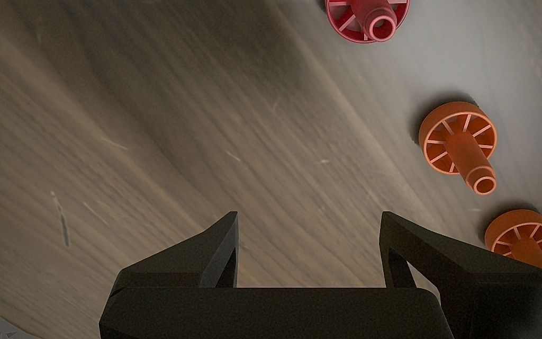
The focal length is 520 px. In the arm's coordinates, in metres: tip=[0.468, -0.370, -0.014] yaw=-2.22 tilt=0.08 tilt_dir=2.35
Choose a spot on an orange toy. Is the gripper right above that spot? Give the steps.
Orange toy: at (462, 147)
Spot straight below the gripper: (301, 128)
Offset right in the picture ≈ 0.070 m
Offset up in the picture ≈ 0.005 m (as if seen from straight overhead; perspective puts the point's pixel below the landing spot)
Picture right, in the arm's axes = (cos(yaw), sin(yaw)) = (cos(-2.22), sin(-2.22)) = (-0.605, -0.797)
Picture up, in the arm's axes = (-sin(yaw), cos(yaw)) = (0.797, -0.605)
Move = offset right × picture right + offset up × picture up = 0.070 × (-0.605, -0.797) + 0.005 × (0.797, -0.605) = (-0.038, -0.059) m
Goal = tip + move = (0.468, -0.370) + (-0.038, -0.059) = (0.430, -0.429) m
Length of the move = √((-0.038)² + (-0.059)²) = 0.070 m
Lined up (within 0.02 m)? 0.070 ≥ 0.02, so no
